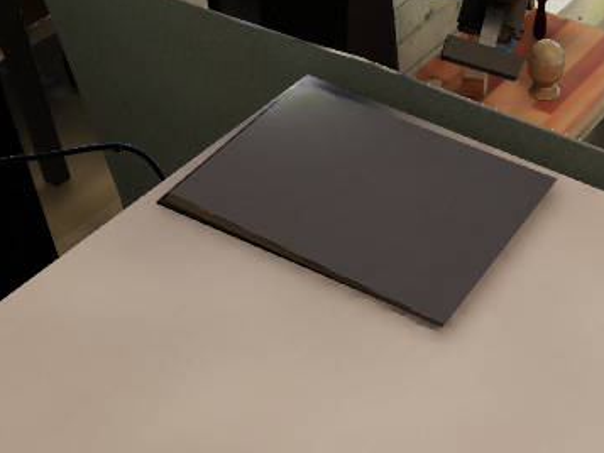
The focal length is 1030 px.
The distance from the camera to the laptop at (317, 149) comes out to 39.0 in.
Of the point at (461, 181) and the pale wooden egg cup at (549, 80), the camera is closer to the point at (461, 181).
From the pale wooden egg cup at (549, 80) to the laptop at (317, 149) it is 17.4 in.
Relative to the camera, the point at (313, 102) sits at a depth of 41.3 in.
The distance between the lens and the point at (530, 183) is 36.4 in.
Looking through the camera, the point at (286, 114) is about 40.8 in away.
